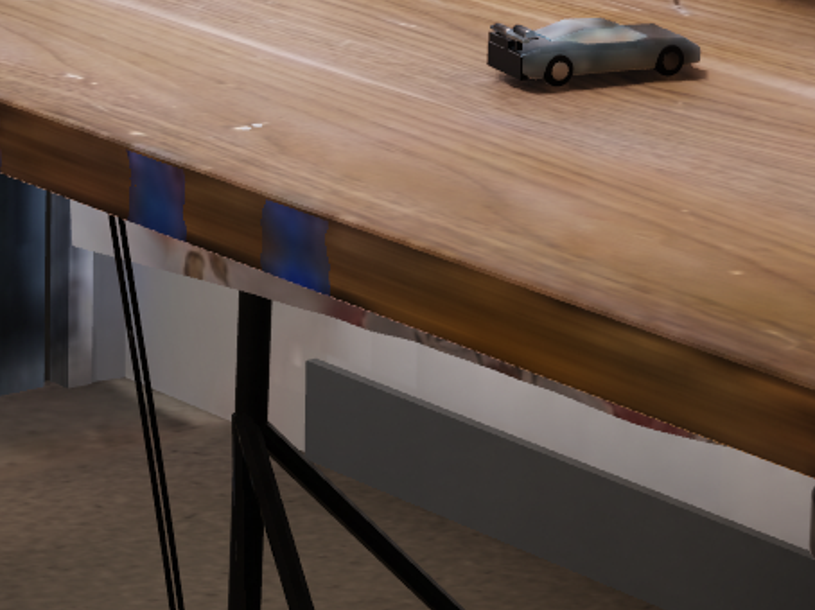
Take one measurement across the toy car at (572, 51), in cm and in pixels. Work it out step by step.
Real span ≈ 6.9 cm
Edges: (486, 57), (696, 43)
Span in pixels = √((696 − 486)² + (57 − 43)²) = 210 px
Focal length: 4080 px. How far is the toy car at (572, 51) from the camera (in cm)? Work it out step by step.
Distance from the camera = focal length × real span / span in pixels = 4080 × 6.9 / 210 = 134.1 cm
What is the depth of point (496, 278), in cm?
110.8
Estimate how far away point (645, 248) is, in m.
1.138
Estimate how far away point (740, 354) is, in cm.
104.4
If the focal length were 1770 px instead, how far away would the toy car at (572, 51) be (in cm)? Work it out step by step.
Distance from the camera = focal length × real span / span in pixels = 1770 × 6.9 / 210 = 58.2 cm
